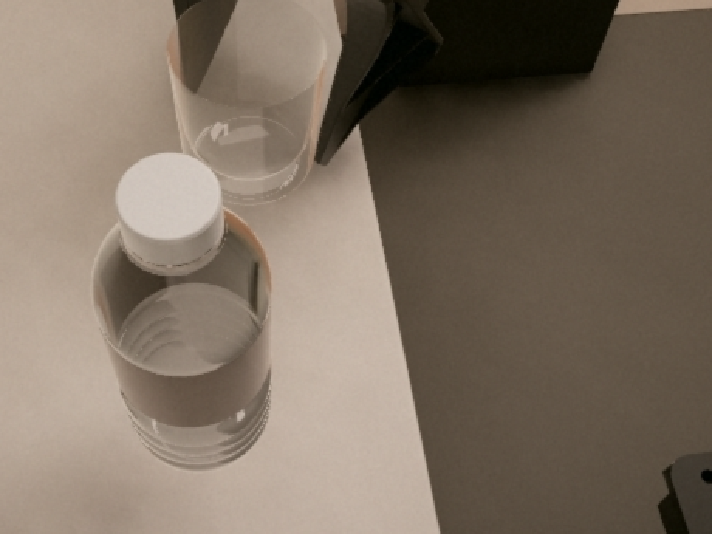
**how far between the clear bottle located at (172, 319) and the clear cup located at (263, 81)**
approximately 22.8 cm

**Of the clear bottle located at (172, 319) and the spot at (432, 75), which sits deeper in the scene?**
the spot at (432, 75)

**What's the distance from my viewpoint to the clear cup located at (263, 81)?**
approximately 51.2 cm

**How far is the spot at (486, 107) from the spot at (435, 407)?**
approximately 22.5 cm

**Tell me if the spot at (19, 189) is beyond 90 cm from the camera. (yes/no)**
no

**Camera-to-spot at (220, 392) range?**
approximately 35.0 cm

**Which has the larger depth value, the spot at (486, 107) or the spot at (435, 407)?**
the spot at (486, 107)

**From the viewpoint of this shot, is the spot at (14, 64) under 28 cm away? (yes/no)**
no

